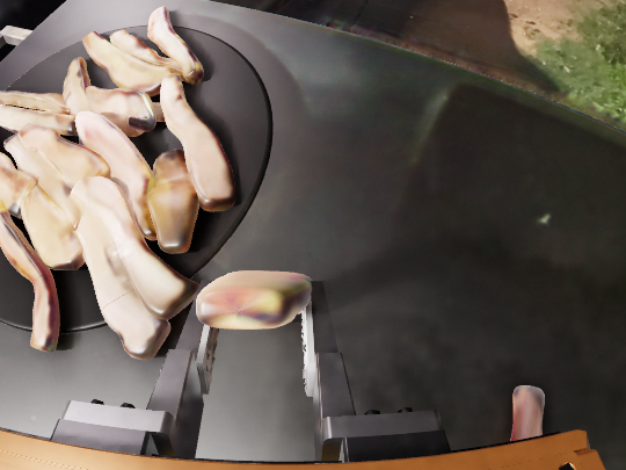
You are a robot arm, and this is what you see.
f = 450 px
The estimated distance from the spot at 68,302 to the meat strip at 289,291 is 21cm.
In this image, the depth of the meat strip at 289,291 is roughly 13cm.
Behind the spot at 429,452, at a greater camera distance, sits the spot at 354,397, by 16cm.
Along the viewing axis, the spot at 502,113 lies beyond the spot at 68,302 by 6cm.
